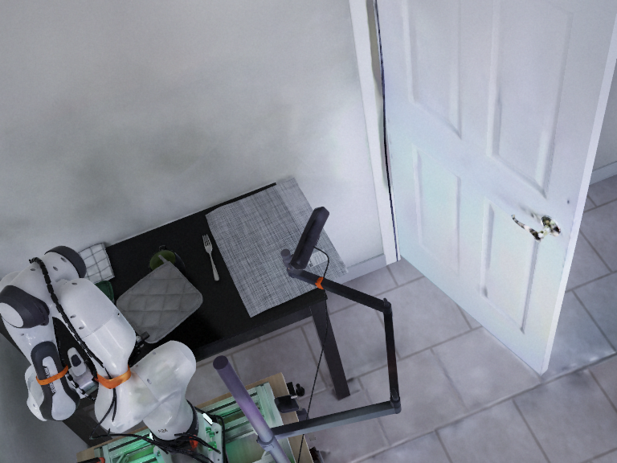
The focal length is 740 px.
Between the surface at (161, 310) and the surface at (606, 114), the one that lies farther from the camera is the surface at (606, 114).
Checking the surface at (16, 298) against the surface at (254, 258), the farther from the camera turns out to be the surface at (254, 258).
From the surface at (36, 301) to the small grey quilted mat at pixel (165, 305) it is 0.58 m.
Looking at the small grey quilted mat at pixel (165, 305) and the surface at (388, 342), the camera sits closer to the surface at (388, 342).
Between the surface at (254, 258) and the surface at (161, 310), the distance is 0.37 m.
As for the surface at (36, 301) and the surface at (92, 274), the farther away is the surface at (92, 274).
